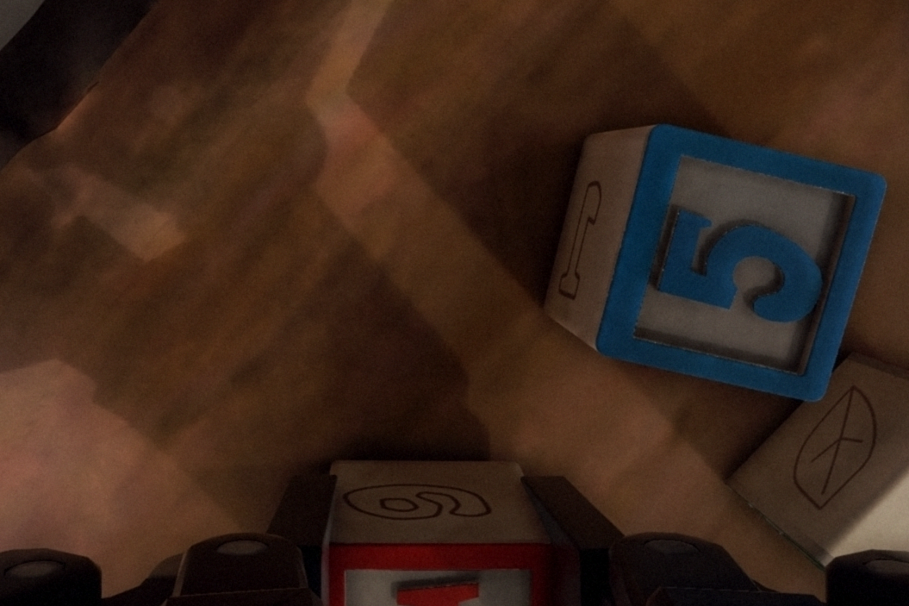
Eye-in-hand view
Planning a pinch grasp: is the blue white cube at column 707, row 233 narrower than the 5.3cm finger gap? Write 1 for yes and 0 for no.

1

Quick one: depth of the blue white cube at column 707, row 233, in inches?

Approximately 4in.

